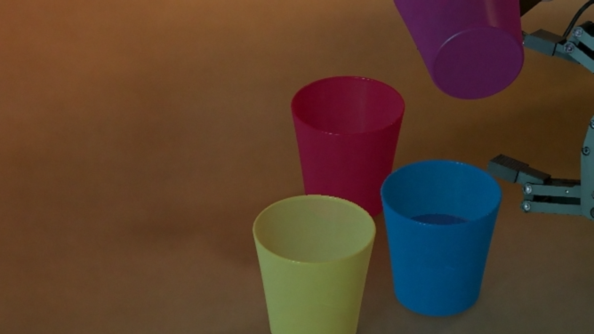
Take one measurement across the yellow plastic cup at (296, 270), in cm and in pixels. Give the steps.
Actual size ≈ 6.8 cm
Edges: (259, 263), (364, 284)
Size in the image = sqrt((364 - 259)^2 + (284 - 263)^2) = 107 px
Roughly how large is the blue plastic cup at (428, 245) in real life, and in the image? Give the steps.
Actual size ≈ 10.3 cm
Edges: (413, 311), (449, 160)
Size in the image = sqrt((449 - 413)^2 + (311 - 160)^2) = 155 px
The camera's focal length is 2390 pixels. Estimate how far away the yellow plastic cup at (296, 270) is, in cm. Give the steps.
Depth = focal length * actual size / size in the image = 2390 * 6.8 / 107 = 151.9 cm
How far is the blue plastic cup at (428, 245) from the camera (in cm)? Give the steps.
Depth = focal length * actual size / size in the image = 2390 * 10.3 / 155 = 158.8 cm
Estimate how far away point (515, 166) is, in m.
1.368
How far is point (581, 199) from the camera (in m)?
1.342
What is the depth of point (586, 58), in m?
1.323
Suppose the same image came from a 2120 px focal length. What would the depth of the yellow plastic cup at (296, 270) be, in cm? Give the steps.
Depth = focal length * actual size / size in the image = 2120 * 6.8 / 107 = 134.7 cm
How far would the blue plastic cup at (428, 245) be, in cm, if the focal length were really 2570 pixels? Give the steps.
Depth = focal length * actual size / size in the image = 2570 * 10.3 / 155 = 170.8 cm
